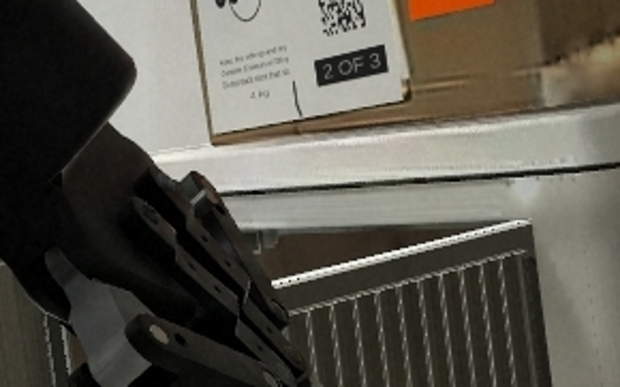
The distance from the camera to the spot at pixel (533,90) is 0.733 m.
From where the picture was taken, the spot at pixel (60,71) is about 0.410 m away.
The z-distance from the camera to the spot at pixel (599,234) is 0.605 m.
